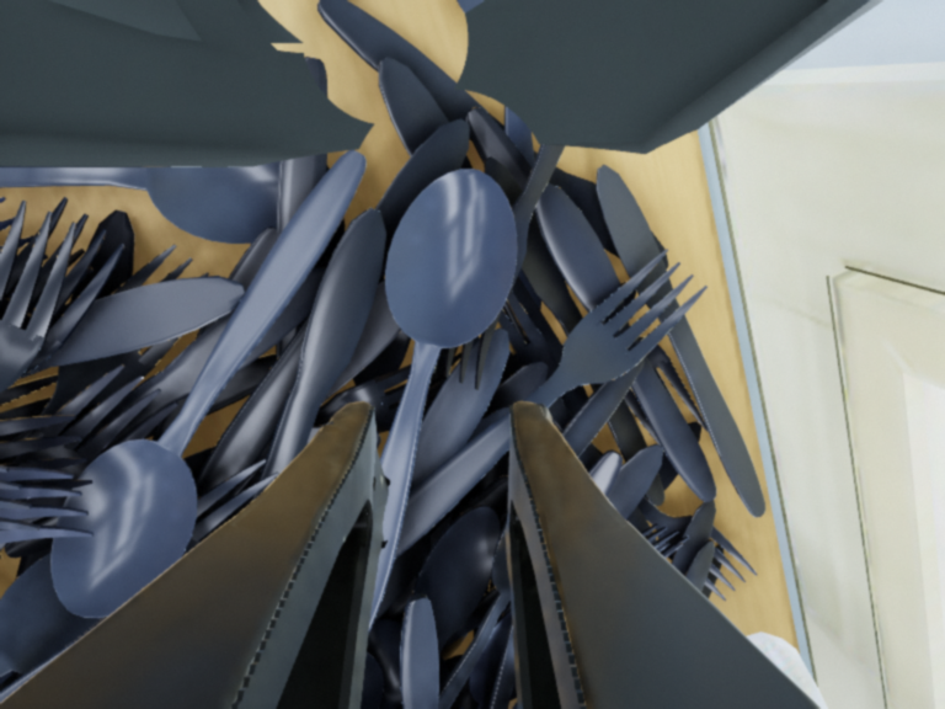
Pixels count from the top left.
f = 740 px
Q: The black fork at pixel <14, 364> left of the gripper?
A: yes
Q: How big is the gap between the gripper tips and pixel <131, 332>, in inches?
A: 5.2 inches
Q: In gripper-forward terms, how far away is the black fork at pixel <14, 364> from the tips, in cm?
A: 7.1 centimetres
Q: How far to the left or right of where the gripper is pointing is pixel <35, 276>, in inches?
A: 4.2 inches to the left
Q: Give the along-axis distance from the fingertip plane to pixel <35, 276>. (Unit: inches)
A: 3.3 inches
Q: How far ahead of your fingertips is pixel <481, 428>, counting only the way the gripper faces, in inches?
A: 3.9 inches
